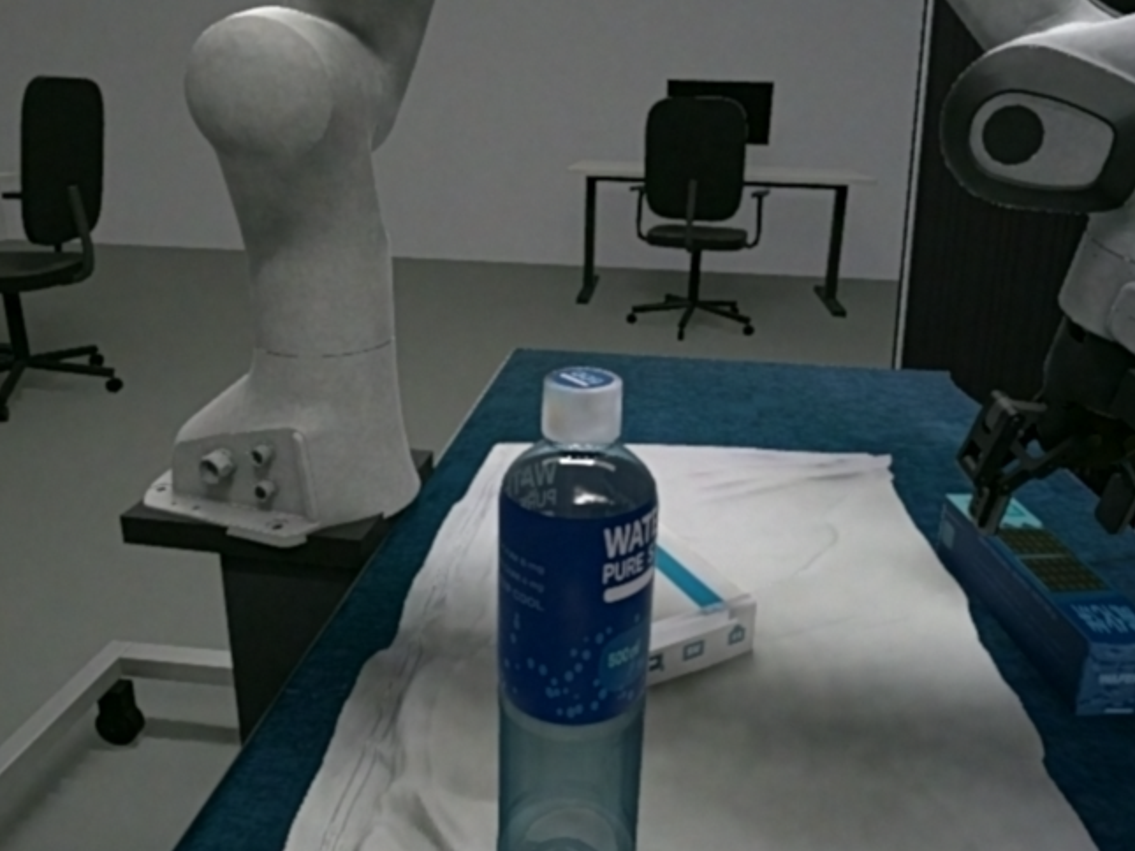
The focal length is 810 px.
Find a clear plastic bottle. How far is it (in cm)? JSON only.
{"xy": [597, 528], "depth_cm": 29.4}
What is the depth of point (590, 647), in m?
0.307
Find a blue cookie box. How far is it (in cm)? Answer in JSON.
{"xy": [1090, 646], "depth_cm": 47.5}
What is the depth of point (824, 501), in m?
0.746
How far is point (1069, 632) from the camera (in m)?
0.494
